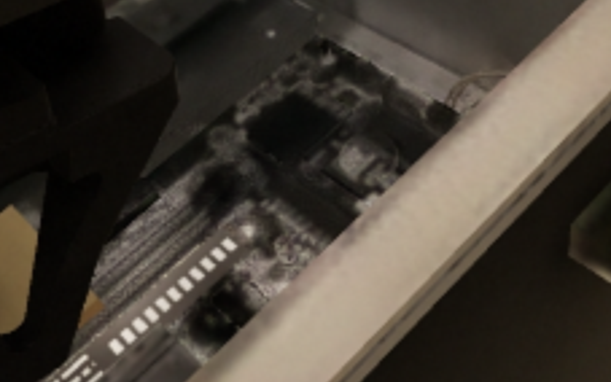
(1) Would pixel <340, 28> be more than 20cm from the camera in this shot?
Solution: yes
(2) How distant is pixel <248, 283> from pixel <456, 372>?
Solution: ~16.5cm
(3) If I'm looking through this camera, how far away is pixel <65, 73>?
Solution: ~12.3cm
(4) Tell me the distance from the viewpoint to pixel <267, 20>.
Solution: ~34.7cm
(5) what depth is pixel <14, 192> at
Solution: ~31.9cm
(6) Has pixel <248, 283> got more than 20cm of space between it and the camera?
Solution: yes
